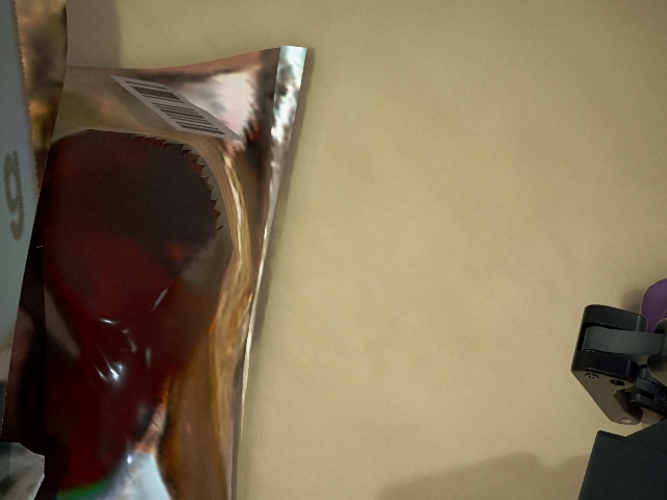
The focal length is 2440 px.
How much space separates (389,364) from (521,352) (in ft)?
0.184

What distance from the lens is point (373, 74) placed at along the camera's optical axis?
42.86 inches

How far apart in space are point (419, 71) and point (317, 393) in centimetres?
16.4

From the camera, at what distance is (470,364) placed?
1023 millimetres

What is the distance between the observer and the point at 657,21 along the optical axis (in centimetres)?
110.2

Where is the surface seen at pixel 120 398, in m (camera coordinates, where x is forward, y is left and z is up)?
(0.953, 0.083, -0.058)

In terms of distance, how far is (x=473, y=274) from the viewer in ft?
3.420

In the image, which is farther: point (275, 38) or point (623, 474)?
point (275, 38)

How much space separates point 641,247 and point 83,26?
269 mm

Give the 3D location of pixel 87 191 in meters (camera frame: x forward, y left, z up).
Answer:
(0.972, 0.098, 0.023)

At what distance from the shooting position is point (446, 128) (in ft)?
3.530

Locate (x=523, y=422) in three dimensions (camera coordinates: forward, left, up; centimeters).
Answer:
(101.1, -7.9, -7.2)

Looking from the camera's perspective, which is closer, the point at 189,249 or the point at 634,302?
the point at 189,249

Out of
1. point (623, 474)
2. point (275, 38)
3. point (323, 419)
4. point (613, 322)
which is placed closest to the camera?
point (623, 474)

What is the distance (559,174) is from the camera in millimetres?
1065

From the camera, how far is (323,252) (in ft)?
3.435

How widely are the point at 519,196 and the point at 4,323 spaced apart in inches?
9.96

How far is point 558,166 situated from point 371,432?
0.151m

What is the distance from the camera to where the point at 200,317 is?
0.974 metres

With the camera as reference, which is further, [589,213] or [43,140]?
[589,213]

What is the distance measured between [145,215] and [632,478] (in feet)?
0.847

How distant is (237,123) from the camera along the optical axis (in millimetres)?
1042

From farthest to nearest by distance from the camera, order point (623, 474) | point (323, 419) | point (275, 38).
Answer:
point (275, 38)
point (323, 419)
point (623, 474)
